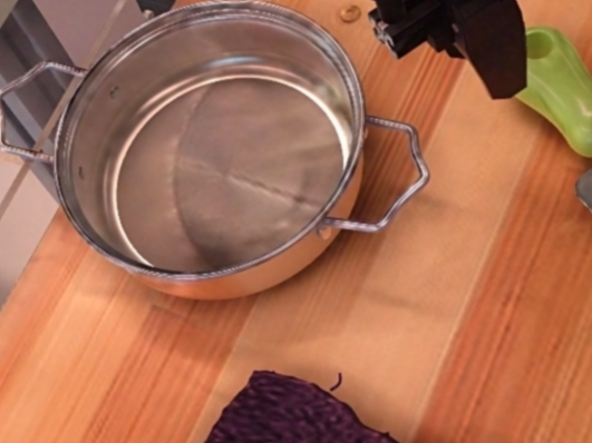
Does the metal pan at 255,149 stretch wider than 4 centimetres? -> yep
